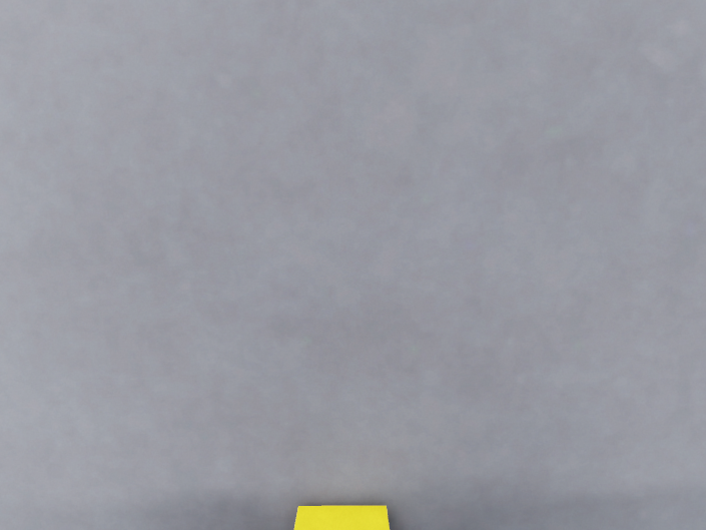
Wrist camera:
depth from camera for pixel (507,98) Roughly 3.4 in.
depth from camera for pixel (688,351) Roughly 3.6 in.
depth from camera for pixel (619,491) Roughly 3.7 in.
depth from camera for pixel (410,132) Roughly 3.4 in.
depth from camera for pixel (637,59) Roughly 3.4 in.
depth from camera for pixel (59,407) Roughly 3.6 in.
